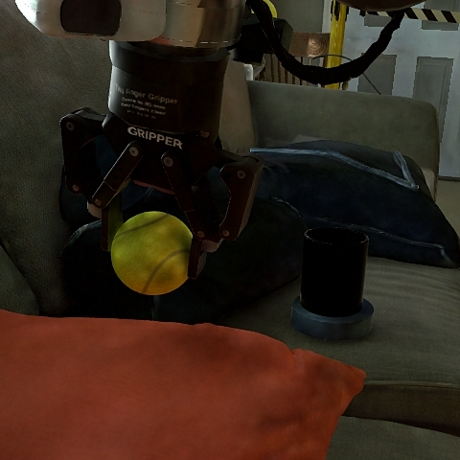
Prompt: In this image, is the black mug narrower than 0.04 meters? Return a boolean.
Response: False

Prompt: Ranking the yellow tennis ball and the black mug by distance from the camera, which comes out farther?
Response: The black mug.

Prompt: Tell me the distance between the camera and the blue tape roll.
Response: 0.736 meters.

